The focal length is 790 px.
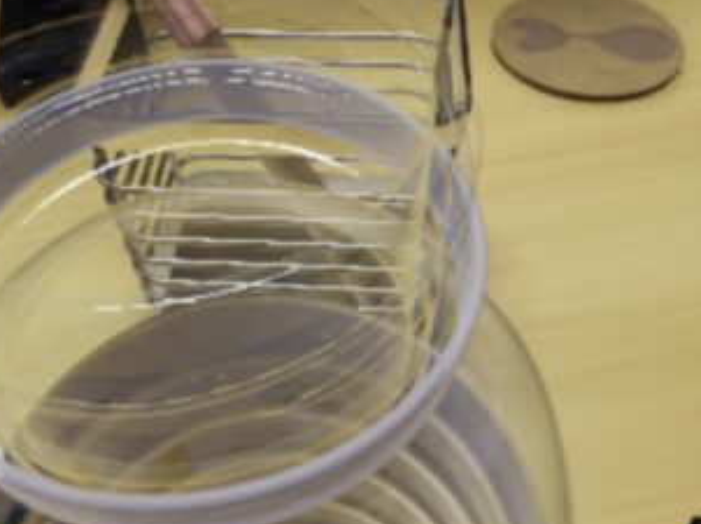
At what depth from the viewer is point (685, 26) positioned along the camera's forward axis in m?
0.41

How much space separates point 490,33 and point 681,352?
19.8 cm

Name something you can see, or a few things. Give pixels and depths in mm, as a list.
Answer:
- clear ribbed container (66, 259): 73 mm
- round tan coaster (583, 43): 390 mm

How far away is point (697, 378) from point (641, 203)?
0.08 meters

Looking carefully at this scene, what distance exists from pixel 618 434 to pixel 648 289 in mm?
64

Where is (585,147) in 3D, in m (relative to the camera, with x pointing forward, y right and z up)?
(0.347, 0.101, 0.049)

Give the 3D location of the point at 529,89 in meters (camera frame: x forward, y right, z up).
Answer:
(0.373, 0.083, 0.080)

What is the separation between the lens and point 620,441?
10.01 inches

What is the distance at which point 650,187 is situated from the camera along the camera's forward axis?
331 millimetres

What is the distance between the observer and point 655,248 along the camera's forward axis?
0.31 meters

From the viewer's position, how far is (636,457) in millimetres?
251

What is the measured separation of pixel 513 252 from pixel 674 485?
0.10 meters

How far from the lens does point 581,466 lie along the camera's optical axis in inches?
9.76

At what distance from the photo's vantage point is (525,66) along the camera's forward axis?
1.237 feet

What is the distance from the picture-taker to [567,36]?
393 mm
